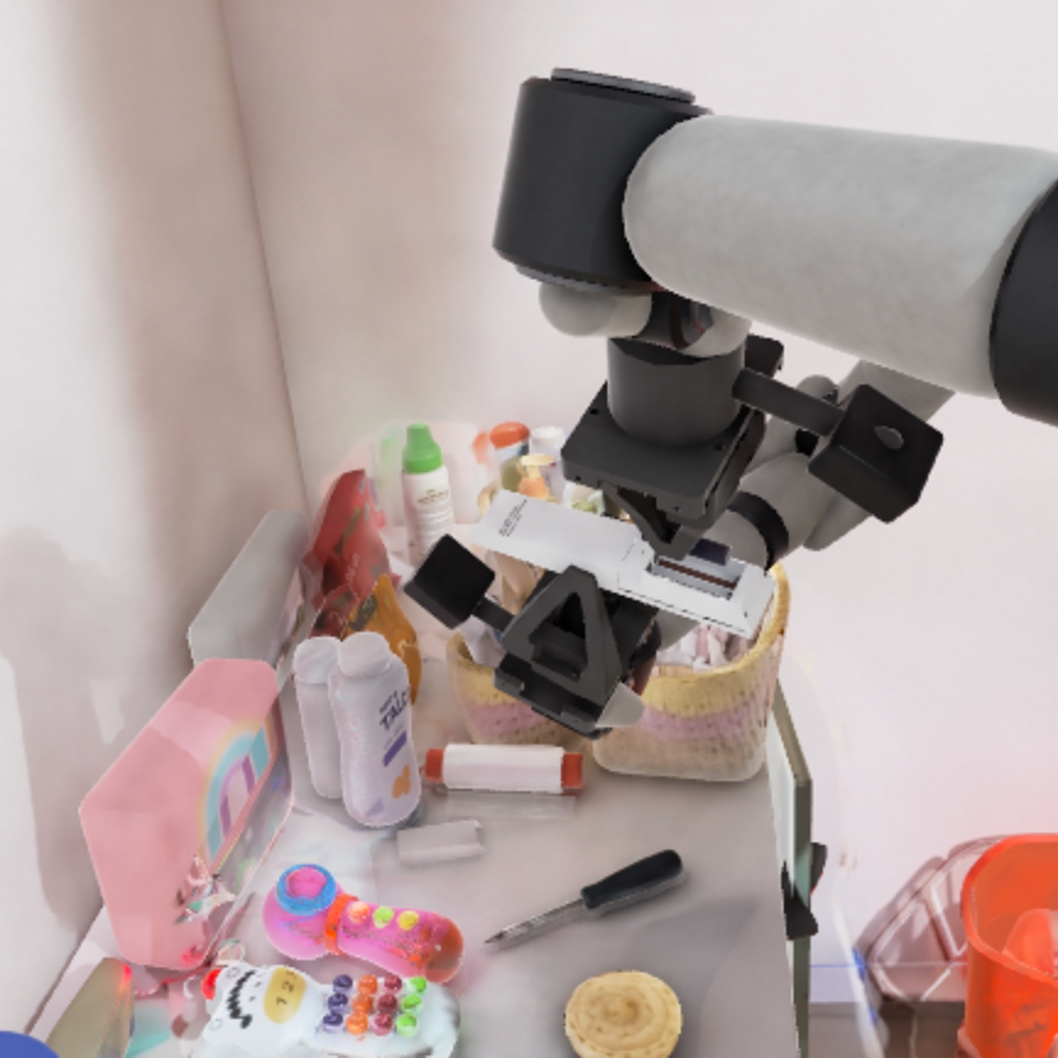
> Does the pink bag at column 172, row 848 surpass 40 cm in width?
Nope
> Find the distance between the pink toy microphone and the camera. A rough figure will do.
~89 cm
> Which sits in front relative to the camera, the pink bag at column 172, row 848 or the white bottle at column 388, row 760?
The pink bag
